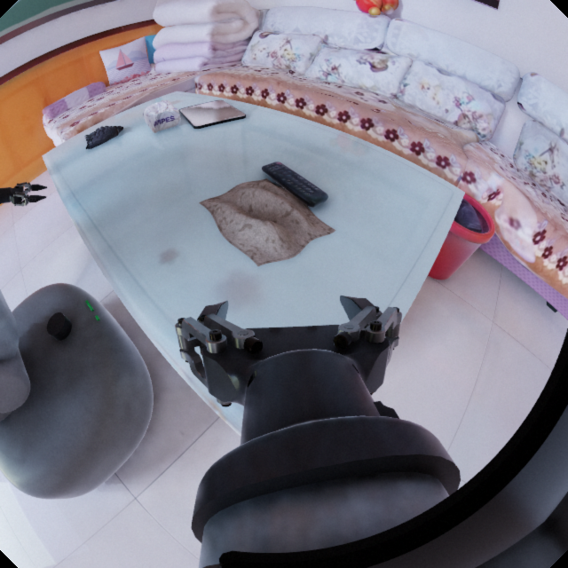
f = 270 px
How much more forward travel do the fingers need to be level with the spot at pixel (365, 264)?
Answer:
14.4 cm
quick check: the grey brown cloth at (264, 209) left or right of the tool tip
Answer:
Left
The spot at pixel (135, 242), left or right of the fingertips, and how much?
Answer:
Left by 23.6 cm
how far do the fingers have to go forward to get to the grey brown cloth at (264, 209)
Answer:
21.3 cm
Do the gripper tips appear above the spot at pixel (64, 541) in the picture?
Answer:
Yes
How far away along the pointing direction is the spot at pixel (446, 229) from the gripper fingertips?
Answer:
21.3 cm
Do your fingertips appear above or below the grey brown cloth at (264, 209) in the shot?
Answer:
Below
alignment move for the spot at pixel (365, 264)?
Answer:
Right by 12.9 cm, up by 0.5 cm
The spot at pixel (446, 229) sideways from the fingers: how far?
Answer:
Right by 33.0 cm
